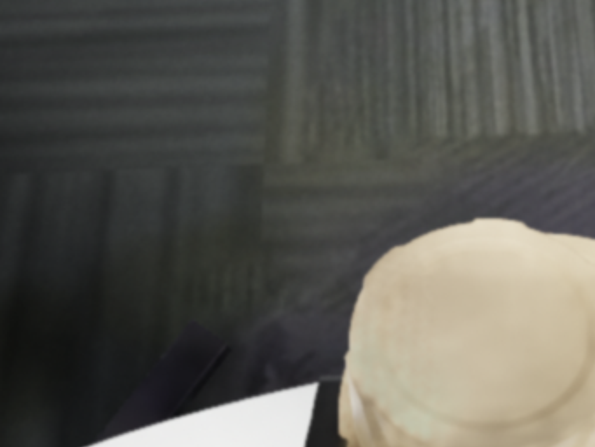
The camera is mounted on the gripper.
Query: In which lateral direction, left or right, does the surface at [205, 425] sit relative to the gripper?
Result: left
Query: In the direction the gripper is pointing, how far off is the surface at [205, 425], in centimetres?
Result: 27.5cm
